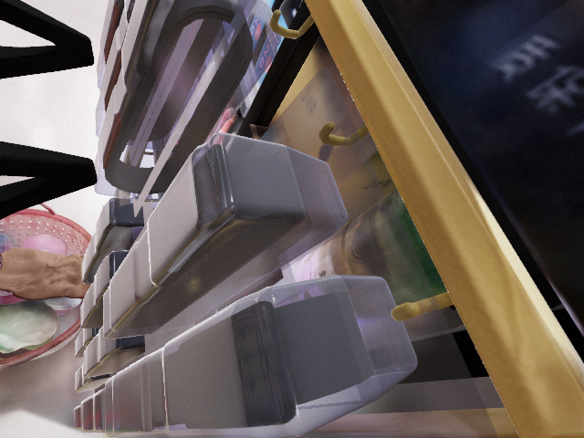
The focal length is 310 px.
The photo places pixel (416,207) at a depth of 11.4 cm.
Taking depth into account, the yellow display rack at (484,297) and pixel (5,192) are 17.7 cm apart.
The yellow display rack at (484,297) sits 9.7 cm from the camera.
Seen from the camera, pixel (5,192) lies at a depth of 11.8 cm.
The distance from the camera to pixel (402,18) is 17.2 cm.
